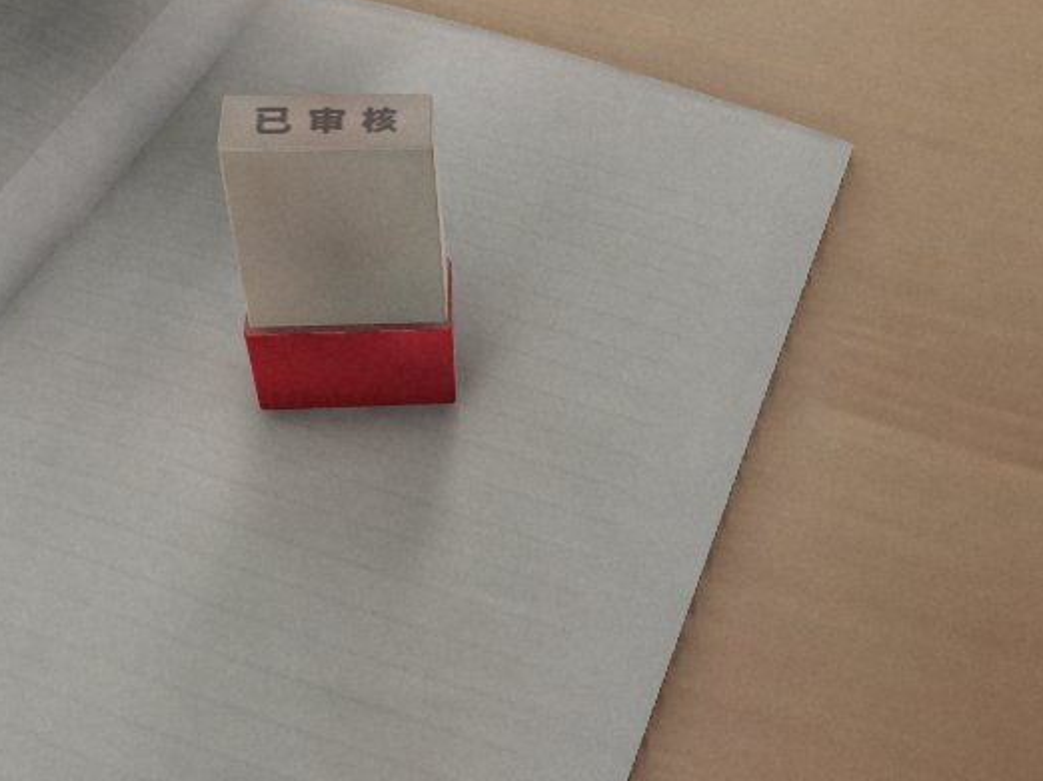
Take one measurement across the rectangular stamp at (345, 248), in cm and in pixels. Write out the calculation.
True size: about 3.5 cm
Opposite edges: (236, 257), (445, 240)
Size in the image = sqrt((445 - 236)^2 + (257 - 240)^2) = 210 px
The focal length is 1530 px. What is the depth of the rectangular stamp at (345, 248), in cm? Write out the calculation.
Depth = focal length * true size / size in the image = 1530 * 3.5 / 210 = 25.5 cm
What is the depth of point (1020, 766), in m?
0.26
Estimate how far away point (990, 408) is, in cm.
31.3
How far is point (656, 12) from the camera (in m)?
0.39
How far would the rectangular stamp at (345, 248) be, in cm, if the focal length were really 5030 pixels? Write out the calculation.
Depth = focal length * true size / size in the image = 5030 * 3.5 / 210 = 83.8 cm
